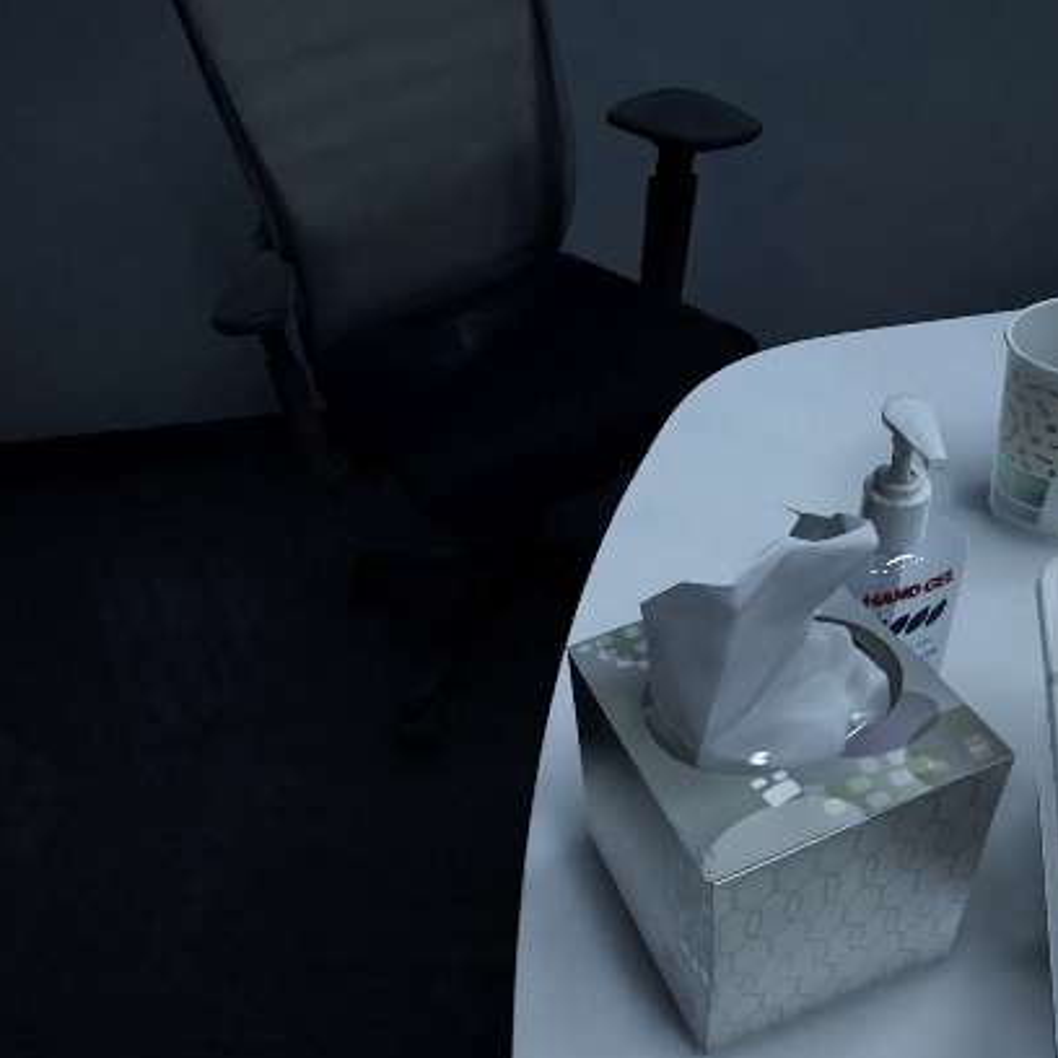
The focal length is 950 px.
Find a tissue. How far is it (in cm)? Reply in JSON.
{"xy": [742, 680], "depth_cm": 31.4}
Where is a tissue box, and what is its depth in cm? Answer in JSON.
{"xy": [737, 950], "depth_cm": 32.2}
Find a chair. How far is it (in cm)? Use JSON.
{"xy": [475, 411], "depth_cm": 110.8}
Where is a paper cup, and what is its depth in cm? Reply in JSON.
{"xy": [1046, 395], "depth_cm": 49.1}
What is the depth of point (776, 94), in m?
1.56
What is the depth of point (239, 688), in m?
1.59
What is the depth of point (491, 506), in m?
1.01
